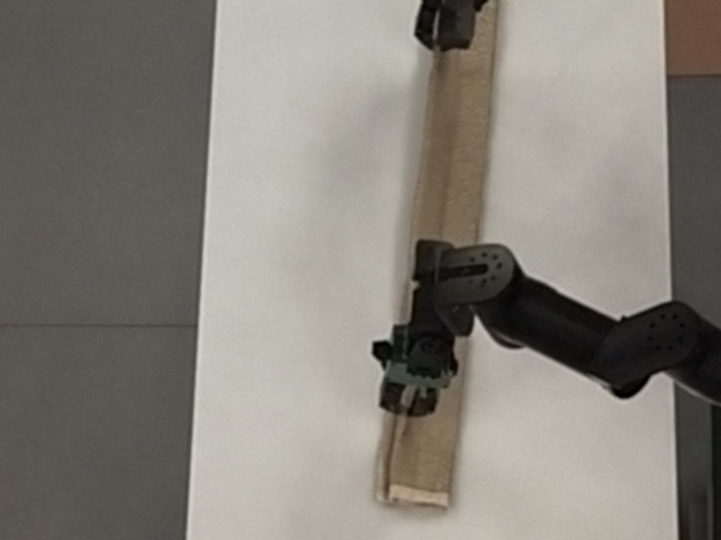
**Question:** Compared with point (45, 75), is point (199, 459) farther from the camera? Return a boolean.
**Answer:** False

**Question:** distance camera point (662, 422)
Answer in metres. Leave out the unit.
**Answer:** 4.28

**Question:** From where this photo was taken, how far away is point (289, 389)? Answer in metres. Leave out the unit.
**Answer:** 4.33

